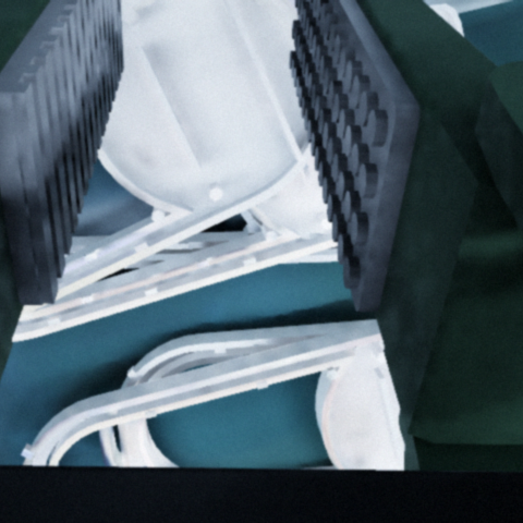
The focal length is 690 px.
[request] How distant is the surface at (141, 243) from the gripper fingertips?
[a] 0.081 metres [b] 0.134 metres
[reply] a
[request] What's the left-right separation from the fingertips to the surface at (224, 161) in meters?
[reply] right: 0.004 metres
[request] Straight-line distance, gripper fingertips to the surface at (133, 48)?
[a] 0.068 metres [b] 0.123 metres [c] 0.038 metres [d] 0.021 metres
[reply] a
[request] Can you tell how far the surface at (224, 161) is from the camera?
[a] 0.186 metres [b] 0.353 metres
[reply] a
